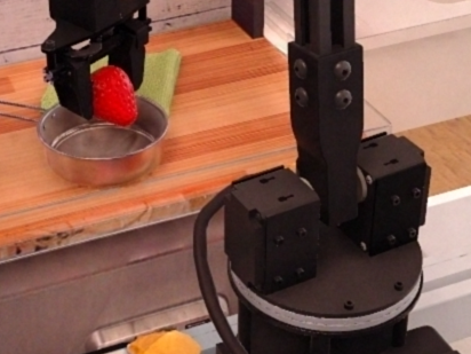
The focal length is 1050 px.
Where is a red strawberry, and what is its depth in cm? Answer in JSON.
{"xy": [113, 88], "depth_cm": 74.3}
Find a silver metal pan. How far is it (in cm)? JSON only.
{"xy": [66, 141], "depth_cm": 80.4}
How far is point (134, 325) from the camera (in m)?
0.794
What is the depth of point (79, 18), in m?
0.724
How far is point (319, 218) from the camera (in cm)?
49.8
